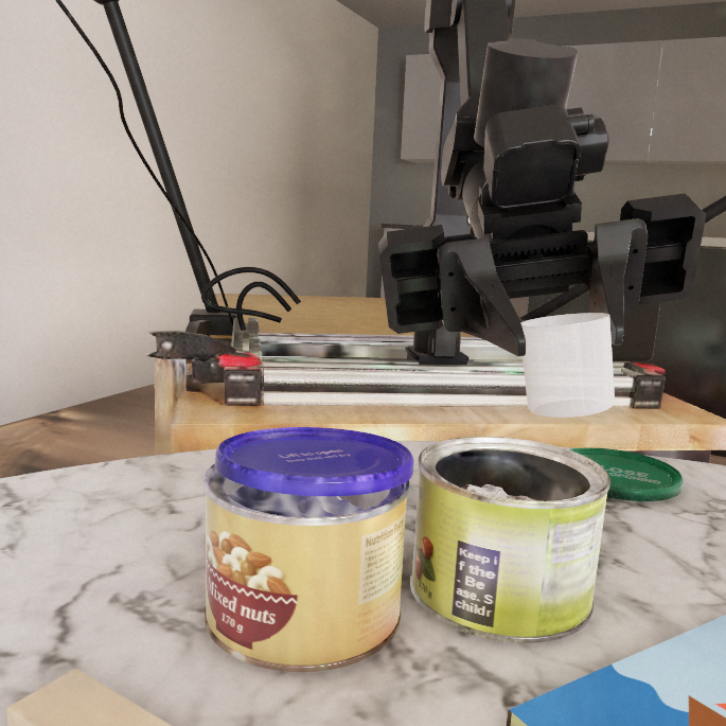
Check: the green can at (477, 569) nearer than 20cm to camera? Yes or no? No
Guess how far the translucent white plastic scoop at (573, 381) is from the lens. Report lengths in cm. 34.4
nearer the camera? the blue lid at (351, 467) or the spot at (390, 408) blue lid at (351, 467)
Camera-wise, the spot at (6, 642) or the spot at (513, 420), which is closer? spot at (6, 642)
The spot at (111, 516) vs the spot at (505, 701): is the first one nearer the camera? Yes or no? No
Which one's nearer, the spot at (10, 489) or the spot at (241, 534)? spot at (241, 534)
